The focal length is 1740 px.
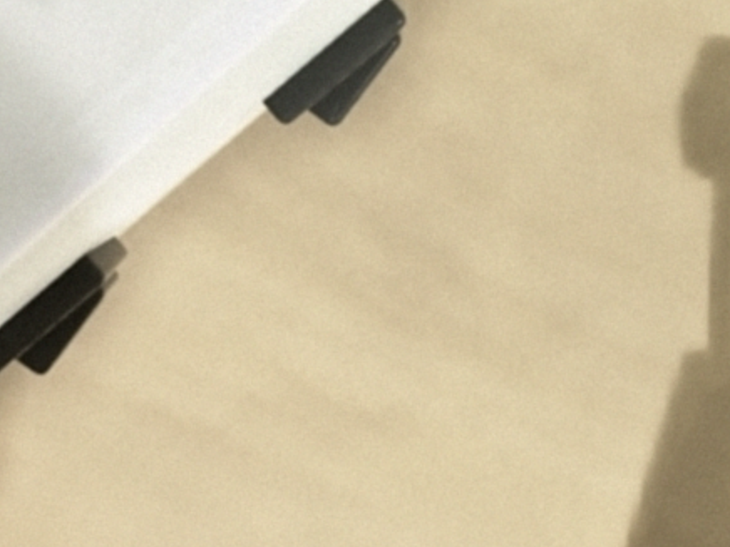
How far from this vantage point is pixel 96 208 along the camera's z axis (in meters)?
0.114

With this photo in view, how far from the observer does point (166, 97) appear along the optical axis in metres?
0.094

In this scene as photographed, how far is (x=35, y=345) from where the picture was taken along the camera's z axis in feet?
0.506

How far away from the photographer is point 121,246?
0.161 meters

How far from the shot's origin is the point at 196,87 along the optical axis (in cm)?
9.4

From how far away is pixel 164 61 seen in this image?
92 millimetres

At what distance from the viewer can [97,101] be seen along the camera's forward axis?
0.093 metres

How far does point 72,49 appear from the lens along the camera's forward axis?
0.304 ft
